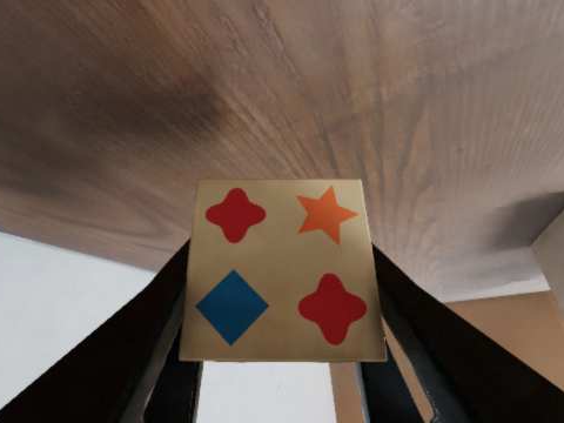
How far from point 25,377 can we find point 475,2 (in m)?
0.39

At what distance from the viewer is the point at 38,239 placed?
0.28 m

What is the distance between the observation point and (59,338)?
28.0cm

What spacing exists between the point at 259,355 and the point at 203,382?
44.2 centimetres

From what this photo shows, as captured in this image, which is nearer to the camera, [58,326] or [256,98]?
[256,98]

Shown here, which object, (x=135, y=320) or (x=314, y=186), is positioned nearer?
(x=135, y=320)

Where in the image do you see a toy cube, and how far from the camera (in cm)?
(310, 272), 7.9 cm

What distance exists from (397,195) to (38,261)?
0.34m

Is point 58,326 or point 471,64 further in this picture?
point 58,326

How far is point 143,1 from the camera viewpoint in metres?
0.10

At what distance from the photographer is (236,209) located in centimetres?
8.5

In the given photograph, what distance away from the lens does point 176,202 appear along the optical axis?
0.777 feet

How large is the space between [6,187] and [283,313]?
231 mm

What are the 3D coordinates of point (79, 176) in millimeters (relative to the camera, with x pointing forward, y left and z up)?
(195, 135, 23)

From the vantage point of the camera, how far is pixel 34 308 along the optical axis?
0.879 feet

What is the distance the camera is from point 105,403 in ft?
0.14

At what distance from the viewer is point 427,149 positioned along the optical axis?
20.0 centimetres

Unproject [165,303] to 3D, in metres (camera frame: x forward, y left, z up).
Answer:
(0.066, 0.026, -0.021)
